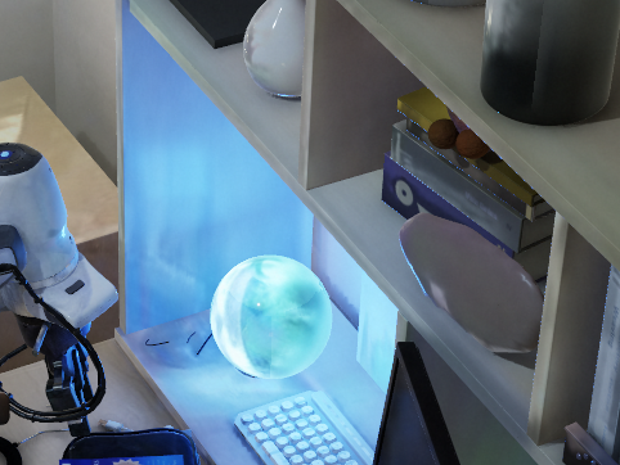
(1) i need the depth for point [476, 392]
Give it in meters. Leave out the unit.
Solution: 2.02
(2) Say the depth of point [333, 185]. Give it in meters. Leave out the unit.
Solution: 2.24
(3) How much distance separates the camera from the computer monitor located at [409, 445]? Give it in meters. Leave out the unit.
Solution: 2.05
